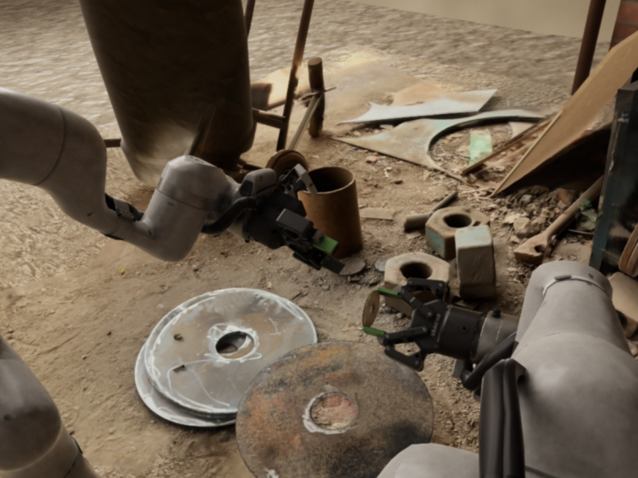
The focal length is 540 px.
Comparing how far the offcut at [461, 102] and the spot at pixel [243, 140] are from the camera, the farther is the offcut at [461, 102].
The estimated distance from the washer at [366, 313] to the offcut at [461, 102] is 184.8 cm.
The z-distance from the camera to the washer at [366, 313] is 83.3 cm.
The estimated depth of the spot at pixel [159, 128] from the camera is 158.1 cm.
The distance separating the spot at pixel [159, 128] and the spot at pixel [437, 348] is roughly 112.9 cm.
